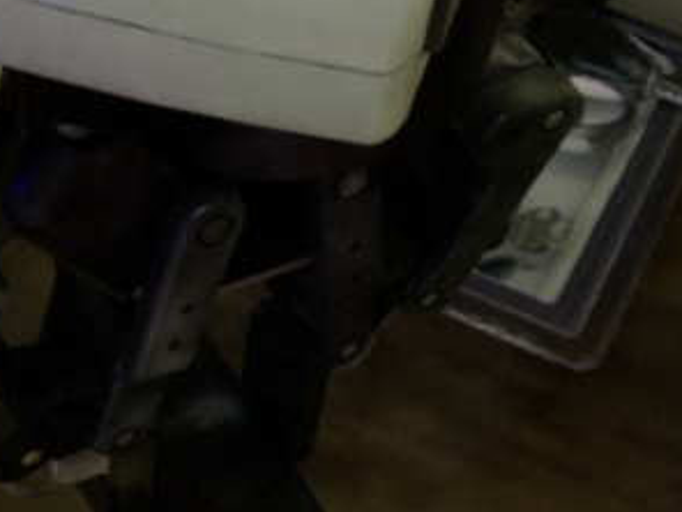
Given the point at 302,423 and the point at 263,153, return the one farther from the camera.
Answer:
the point at 302,423
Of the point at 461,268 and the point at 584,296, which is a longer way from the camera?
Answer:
the point at 584,296
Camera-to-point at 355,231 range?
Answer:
0.245m
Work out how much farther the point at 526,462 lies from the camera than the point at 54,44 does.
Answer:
0.285m
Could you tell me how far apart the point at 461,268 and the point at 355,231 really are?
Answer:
0.044m
